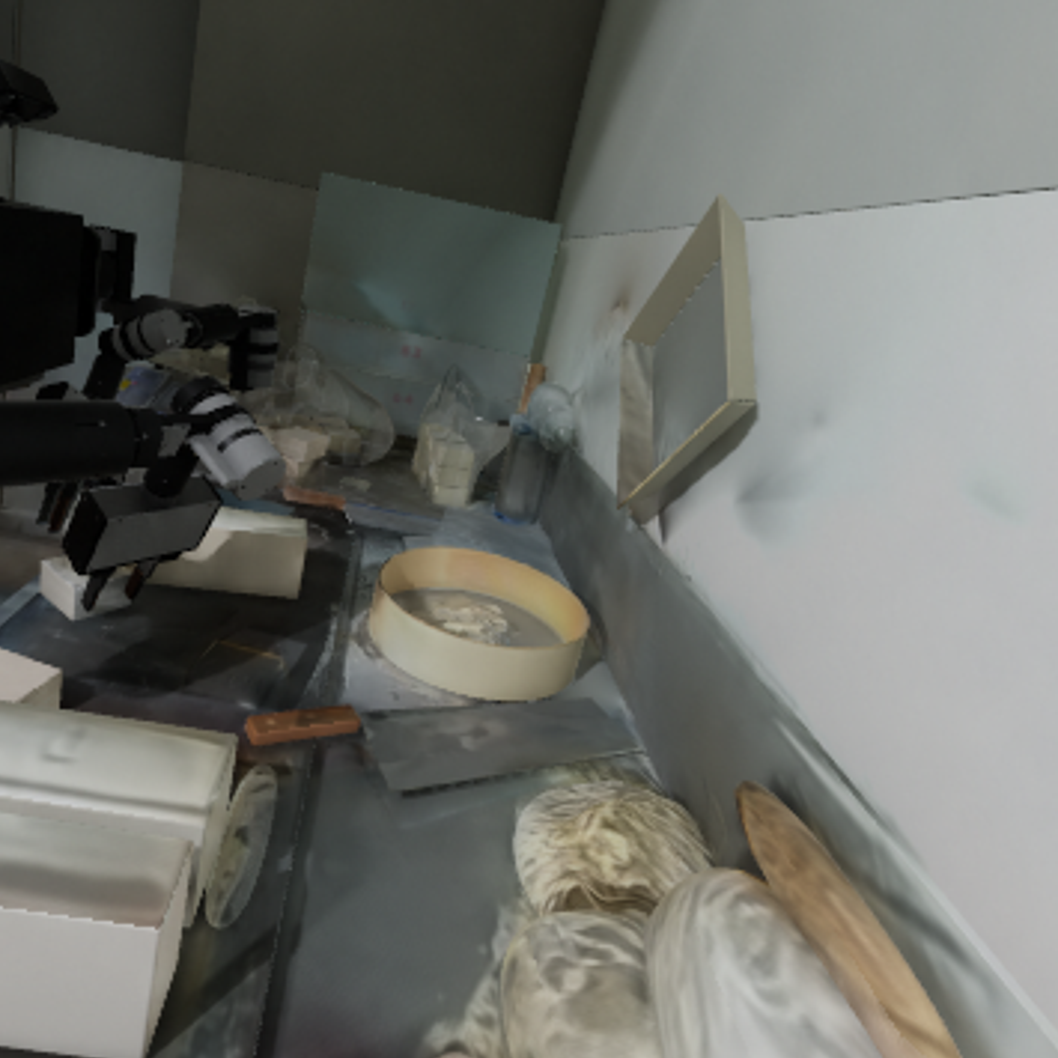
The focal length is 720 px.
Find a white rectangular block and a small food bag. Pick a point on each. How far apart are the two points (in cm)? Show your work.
White rectangular block: at (78, 913), depth ≈ 38.8 cm
Small food bag: at (546, 996), depth ≈ 48.1 cm
Gap across the image ≈ 29.1 cm
Depth gap = 48.1 - 38.8 = 9.3 cm
Total distance = √(gap across the image² + depth gap²) = √(29.1² + 9.3²) = 30.5 cm
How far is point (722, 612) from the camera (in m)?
0.760
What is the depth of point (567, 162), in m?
2.070
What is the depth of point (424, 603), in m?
1.079
